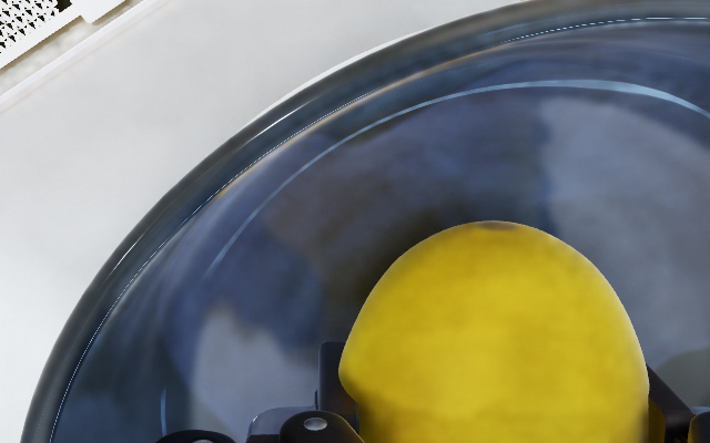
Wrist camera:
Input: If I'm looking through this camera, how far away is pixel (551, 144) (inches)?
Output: Roughly 6.2 inches
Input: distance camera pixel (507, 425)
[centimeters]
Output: Roughly 11.9 centimeters
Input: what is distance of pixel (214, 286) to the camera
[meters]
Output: Roughly 0.154 meters
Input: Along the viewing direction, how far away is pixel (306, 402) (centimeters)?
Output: Roughly 18.1 centimeters
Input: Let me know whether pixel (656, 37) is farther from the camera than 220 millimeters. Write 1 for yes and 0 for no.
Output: 0
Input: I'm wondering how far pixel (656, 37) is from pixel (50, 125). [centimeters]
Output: Roughly 12.1 centimeters
